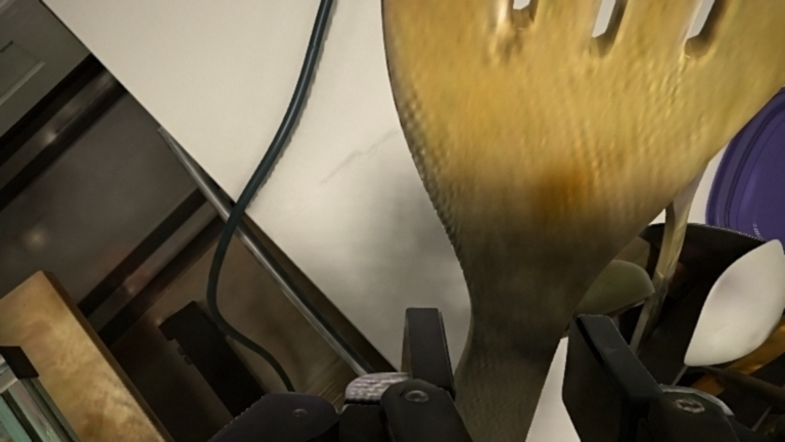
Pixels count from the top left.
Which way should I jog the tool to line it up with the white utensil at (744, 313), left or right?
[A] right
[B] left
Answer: [A]
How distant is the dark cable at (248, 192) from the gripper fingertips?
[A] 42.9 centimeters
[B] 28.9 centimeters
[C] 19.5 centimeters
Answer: [A]
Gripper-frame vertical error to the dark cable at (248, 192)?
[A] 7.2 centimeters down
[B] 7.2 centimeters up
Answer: [A]
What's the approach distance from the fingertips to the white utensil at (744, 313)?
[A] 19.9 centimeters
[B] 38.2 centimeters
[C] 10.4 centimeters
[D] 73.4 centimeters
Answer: [A]
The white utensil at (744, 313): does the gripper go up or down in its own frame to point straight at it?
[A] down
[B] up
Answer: [A]
